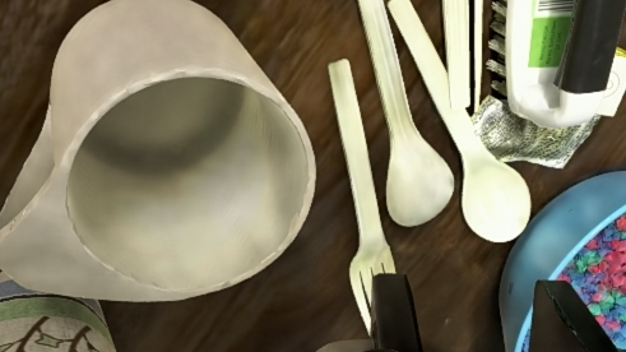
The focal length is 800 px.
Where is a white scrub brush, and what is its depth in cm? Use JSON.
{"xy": [582, 21], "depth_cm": 31.4}
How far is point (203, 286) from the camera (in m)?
0.262
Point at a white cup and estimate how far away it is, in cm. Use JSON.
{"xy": [182, 158], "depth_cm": 34.1}
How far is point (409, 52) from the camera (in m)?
0.368
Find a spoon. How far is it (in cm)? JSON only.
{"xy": [425, 176], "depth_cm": 38.7}
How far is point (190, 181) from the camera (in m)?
0.327
